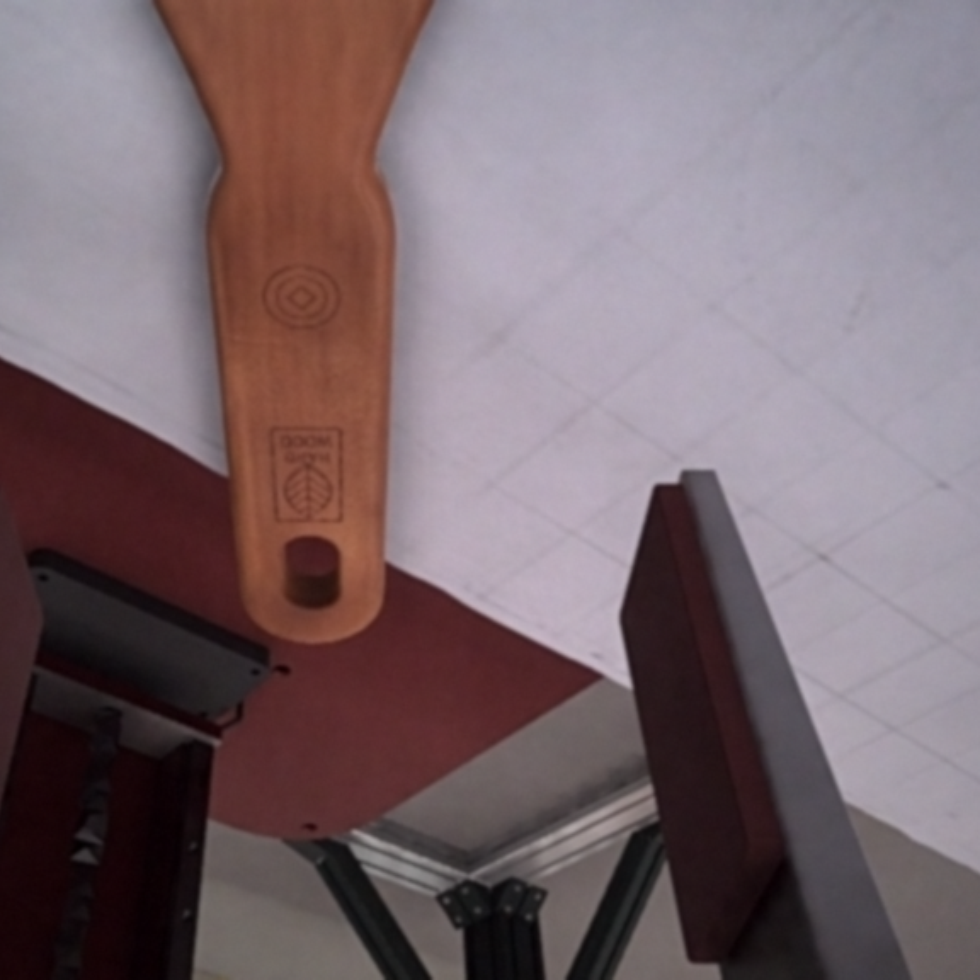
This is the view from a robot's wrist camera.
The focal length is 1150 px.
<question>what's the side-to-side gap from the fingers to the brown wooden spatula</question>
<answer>0.7 centimetres to the left</answer>
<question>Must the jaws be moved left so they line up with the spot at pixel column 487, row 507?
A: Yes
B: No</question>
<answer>B</answer>
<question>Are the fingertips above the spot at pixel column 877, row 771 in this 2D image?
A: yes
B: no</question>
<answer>A</answer>
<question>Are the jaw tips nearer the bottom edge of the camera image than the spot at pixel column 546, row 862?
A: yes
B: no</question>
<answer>B</answer>
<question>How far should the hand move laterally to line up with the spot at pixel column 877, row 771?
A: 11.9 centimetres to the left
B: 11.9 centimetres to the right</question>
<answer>B</answer>
